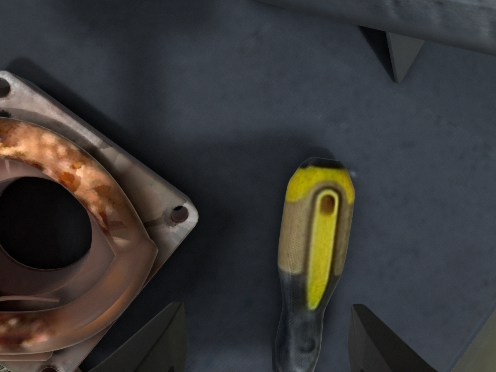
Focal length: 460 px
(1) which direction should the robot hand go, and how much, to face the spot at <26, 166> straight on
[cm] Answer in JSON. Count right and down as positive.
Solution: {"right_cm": -8, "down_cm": -2}
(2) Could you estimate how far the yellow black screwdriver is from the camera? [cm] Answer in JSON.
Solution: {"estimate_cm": 17}
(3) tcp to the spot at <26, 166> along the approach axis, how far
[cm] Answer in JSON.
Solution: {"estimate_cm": 4}
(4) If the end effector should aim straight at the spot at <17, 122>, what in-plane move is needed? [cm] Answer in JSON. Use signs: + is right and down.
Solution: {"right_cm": -7, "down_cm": -4}
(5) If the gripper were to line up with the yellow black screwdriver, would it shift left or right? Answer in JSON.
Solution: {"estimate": "right"}
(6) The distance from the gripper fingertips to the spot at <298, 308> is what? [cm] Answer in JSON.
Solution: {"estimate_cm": 7}
